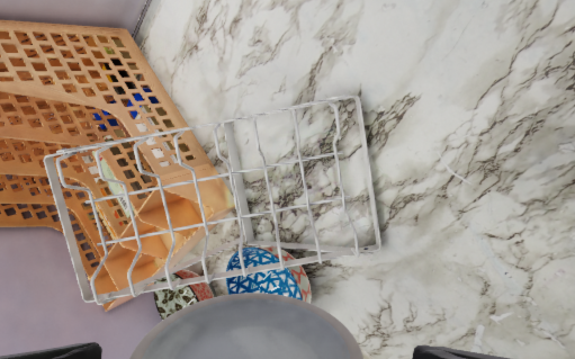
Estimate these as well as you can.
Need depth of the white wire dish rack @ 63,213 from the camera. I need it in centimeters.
38.2cm
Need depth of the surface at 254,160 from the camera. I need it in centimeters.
48.7cm
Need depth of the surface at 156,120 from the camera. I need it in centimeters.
53.1cm
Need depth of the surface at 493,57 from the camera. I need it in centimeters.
31.3cm
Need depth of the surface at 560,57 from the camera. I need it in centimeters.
28.9cm
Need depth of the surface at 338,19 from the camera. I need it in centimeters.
38.2cm
